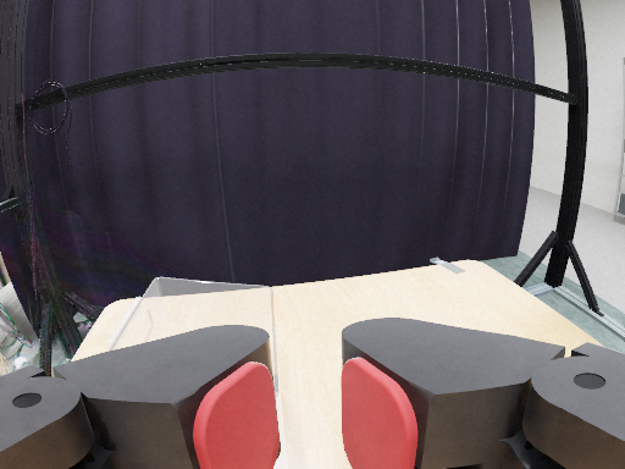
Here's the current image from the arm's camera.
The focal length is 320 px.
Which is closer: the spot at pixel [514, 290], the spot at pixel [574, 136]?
The spot at pixel [514, 290]
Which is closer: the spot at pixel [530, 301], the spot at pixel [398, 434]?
The spot at pixel [398, 434]
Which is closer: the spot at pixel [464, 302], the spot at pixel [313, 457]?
The spot at pixel [313, 457]
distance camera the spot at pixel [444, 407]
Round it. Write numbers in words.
Four centimetres
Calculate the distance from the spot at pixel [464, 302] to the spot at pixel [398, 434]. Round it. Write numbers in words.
Thirty-seven centimetres
